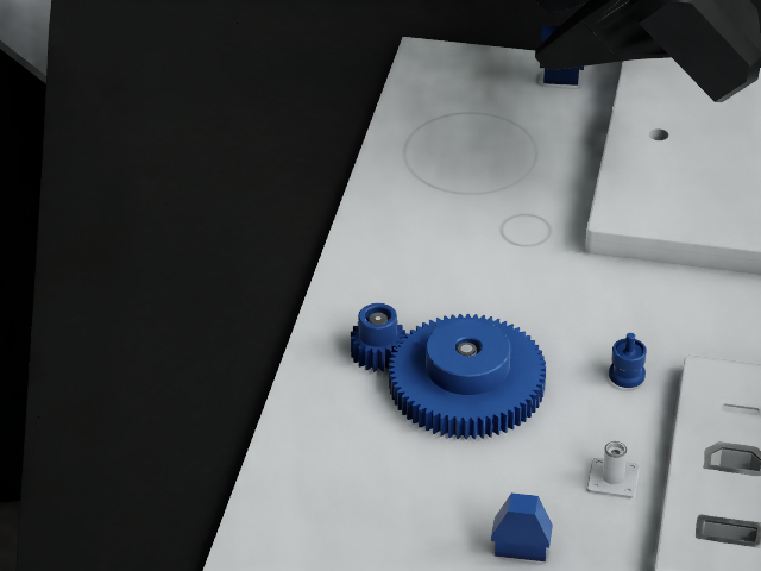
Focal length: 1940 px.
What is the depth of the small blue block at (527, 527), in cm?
70.2
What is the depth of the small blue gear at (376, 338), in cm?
77.6
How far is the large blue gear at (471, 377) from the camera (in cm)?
77.1
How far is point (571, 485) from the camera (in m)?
0.733
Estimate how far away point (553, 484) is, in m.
0.733
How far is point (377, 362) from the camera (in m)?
0.781
